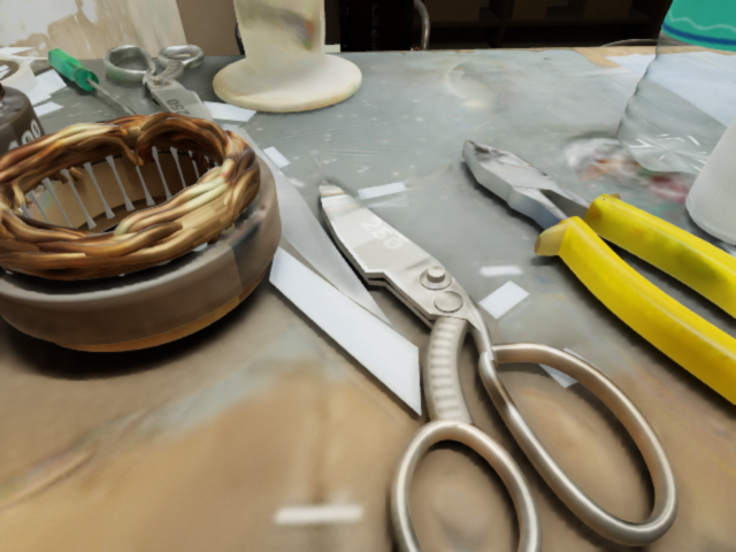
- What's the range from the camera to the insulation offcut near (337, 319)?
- 8.3 inches
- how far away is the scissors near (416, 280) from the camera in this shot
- 8.5 inches
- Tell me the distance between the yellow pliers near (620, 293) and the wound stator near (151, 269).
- 7.8 inches
